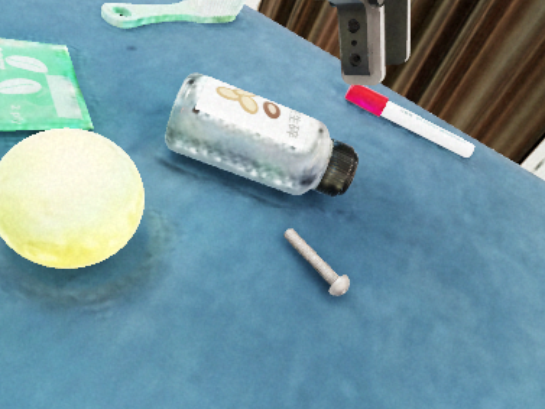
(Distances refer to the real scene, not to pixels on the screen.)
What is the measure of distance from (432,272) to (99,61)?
30.6cm

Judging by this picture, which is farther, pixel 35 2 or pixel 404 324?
pixel 35 2

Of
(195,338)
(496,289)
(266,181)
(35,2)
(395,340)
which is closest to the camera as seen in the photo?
(195,338)

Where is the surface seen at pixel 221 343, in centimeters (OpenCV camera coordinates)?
(-2.6, 7.2, 24.3)

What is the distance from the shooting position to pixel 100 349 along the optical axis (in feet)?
0.726

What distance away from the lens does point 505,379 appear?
0.949 feet

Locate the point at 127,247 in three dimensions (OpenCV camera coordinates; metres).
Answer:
(-0.080, 0.024, 0.264)

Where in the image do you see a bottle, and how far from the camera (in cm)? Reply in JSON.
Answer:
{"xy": [243, 119], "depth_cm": 29.9}

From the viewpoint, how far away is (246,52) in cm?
47.1

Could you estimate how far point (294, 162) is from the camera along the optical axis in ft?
1.002

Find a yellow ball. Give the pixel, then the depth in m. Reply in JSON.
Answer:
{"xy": [86, 190], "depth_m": 0.204}

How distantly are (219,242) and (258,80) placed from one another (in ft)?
0.683

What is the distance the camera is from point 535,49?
637 millimetres

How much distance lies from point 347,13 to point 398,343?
0.190m

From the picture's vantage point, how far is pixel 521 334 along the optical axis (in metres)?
0.322

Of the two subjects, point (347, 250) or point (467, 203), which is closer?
point (347, 250)

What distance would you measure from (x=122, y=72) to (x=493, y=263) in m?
0.335

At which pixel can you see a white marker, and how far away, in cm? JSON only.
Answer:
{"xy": [414, 120], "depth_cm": 46.3}

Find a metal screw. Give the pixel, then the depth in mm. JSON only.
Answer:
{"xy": [304, 247], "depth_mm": 297}

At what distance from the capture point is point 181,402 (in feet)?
0.710

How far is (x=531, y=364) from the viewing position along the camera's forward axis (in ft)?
1.002
